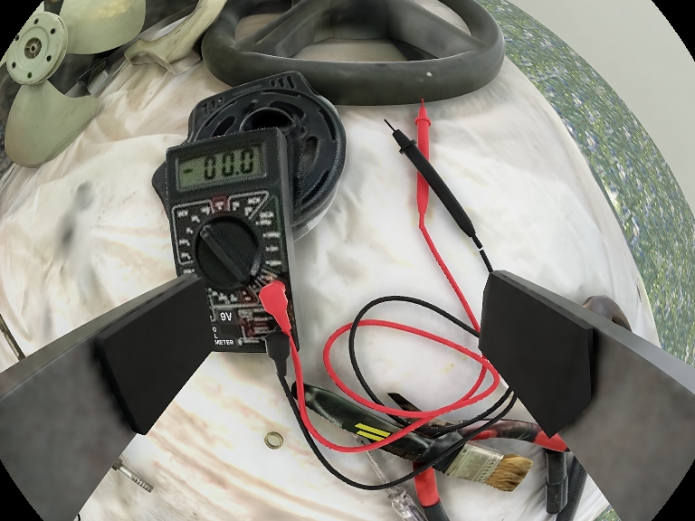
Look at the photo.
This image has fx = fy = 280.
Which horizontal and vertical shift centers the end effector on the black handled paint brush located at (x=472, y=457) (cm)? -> 7.8 cm to the right; 11.6 cm down
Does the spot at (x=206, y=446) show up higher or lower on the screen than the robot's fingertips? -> lower
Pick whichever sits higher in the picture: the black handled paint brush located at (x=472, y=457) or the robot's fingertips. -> the robot's fingertips
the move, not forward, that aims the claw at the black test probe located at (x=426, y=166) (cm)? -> 5.5 cm to the right; 5.5 cm up
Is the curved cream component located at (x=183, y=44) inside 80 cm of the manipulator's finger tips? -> yep
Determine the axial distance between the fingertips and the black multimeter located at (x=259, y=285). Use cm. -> approximately 6.3 cm
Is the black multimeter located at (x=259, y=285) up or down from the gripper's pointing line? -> down
